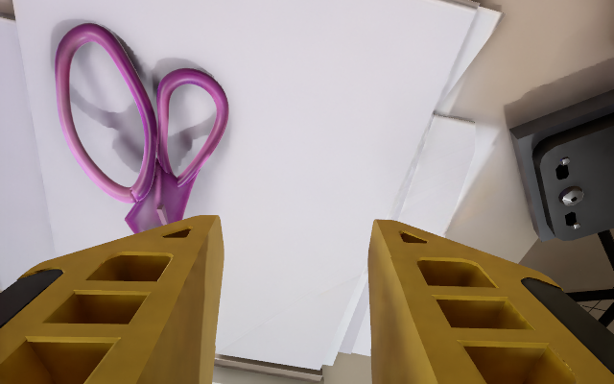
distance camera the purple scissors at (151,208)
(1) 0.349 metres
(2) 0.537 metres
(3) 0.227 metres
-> 3
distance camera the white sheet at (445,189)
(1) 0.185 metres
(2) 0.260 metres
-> 2
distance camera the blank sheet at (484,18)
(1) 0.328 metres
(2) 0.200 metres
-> 2
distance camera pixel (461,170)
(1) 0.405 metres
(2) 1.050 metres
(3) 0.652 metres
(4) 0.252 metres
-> 4
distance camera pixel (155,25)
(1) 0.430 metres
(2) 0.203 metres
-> 2
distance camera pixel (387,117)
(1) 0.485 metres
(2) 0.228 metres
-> 2
